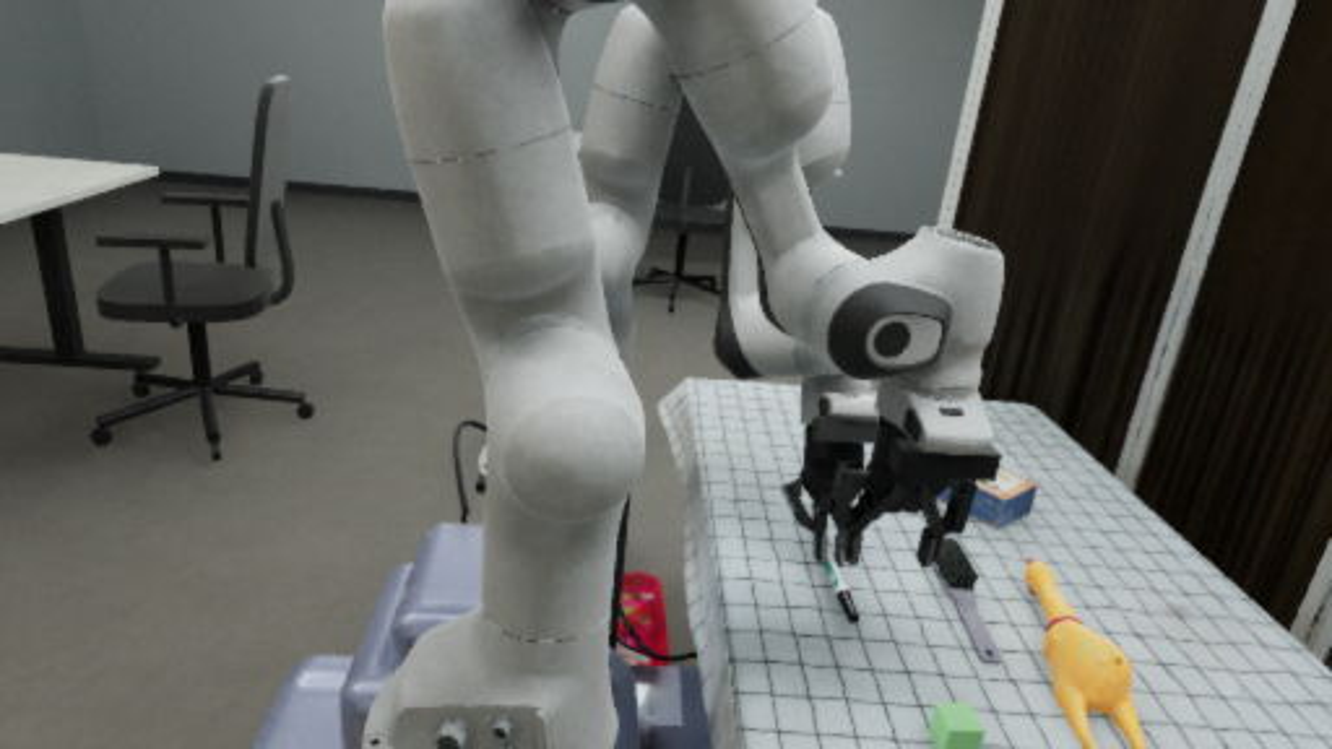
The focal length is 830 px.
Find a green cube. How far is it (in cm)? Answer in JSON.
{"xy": [961, 724], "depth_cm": 77.7}
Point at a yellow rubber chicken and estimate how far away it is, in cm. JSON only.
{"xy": [1083, 680], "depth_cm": 85.0}
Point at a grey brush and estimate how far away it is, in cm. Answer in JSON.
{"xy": [950, 560], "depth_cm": 104.3}
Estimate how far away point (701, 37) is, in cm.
55.9
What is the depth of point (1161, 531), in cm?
122.9
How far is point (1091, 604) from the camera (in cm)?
103.9
